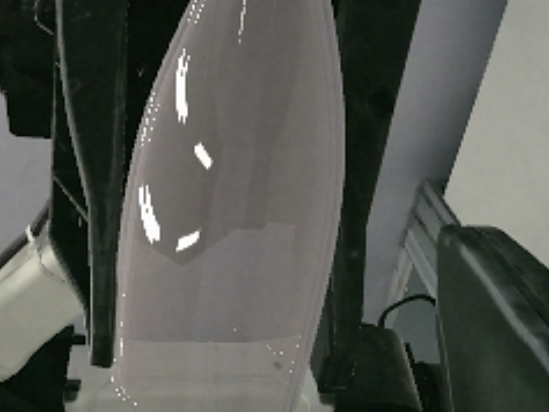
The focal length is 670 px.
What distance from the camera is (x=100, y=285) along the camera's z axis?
6.64 inches

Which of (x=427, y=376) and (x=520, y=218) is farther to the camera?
(x=520, y=218)

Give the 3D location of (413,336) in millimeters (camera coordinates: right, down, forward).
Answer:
(150, 146, 798)

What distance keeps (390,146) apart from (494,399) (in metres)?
0.691

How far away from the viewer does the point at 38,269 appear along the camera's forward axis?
0.382 m

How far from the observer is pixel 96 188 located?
7.04 inches

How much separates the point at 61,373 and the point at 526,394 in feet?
1.513

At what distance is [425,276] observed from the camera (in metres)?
0.779

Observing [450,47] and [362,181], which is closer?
[362,181]

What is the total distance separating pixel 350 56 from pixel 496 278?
0.122 meters

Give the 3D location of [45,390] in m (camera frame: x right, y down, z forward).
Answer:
(-0.164, 0.133, 0.465)

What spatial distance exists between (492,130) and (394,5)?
19.03 inches

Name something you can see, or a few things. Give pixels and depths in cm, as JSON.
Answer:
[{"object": "clear champagne flute", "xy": [242, 63], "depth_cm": 13.9}]

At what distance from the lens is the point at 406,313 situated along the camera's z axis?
0.821 meters

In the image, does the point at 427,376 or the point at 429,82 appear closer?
the point at 427,376

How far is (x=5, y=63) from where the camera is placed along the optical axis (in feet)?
0.918

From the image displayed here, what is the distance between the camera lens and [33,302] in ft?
1.307

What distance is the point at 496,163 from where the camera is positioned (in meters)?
0.652
